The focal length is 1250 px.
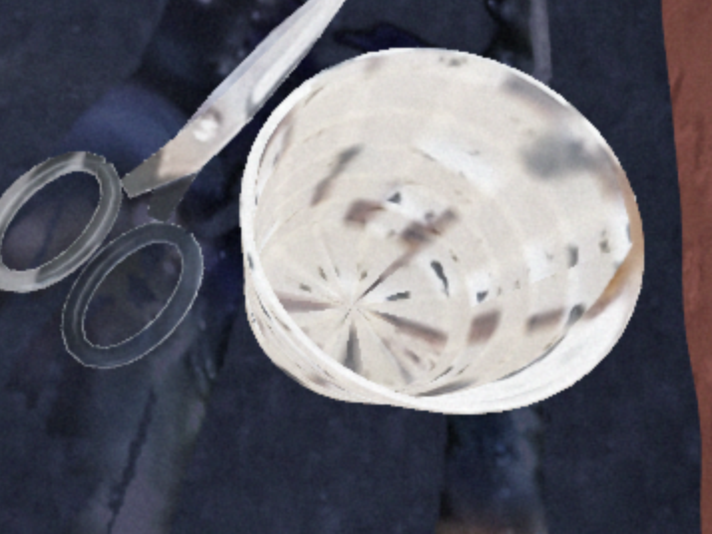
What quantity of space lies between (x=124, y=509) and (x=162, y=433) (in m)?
0.030

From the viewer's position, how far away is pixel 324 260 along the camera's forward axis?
444 millimetres

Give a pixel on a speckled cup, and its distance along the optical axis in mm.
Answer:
[379,228], 449 mm

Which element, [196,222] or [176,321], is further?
[196,222]

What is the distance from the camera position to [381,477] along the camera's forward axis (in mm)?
438

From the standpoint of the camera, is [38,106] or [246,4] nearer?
[38,106]

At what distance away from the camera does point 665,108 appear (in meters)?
0.483

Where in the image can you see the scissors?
(252, 94)

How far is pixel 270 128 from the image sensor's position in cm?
29.7

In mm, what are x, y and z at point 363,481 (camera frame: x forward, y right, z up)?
(436, 2, -73)

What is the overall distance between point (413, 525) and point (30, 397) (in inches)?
5.59

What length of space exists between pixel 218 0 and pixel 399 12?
0.069m

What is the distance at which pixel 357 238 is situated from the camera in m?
0.448

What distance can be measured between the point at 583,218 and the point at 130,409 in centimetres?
15.5

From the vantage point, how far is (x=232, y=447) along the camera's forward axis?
422 millimetres

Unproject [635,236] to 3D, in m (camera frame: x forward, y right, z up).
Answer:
(0.306, 0.066, 0.008)

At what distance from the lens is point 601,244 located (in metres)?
0.324

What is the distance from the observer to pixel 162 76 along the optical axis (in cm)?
44.0
